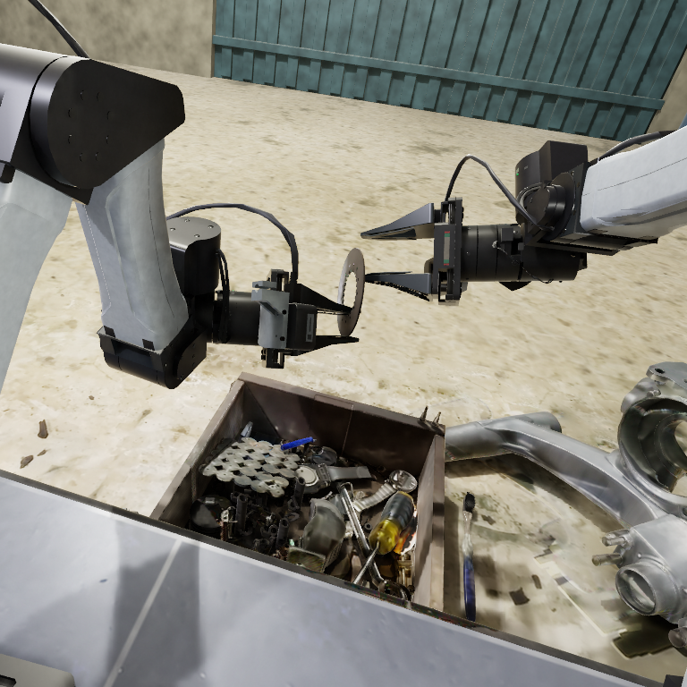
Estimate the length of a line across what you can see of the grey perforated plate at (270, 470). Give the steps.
Physical size ~ 11.2 cm
Edge pixels: (212, 450), (295, 476)
Size in the image = sqrt((295 - 212)**2 + (476 - 450)**2) = 87 px
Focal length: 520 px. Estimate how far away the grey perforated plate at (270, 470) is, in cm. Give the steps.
Depth = focal length * physical size / size in the image = 520 * 11.2 / 87 = 66.9 cm
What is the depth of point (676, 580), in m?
0.56
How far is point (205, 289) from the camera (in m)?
0.51
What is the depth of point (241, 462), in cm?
66.7
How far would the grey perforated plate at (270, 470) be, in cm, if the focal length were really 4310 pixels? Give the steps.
Depth = focal length * physical size / size in the image = 4310 * 11.2 / 87 = 554.9 cm
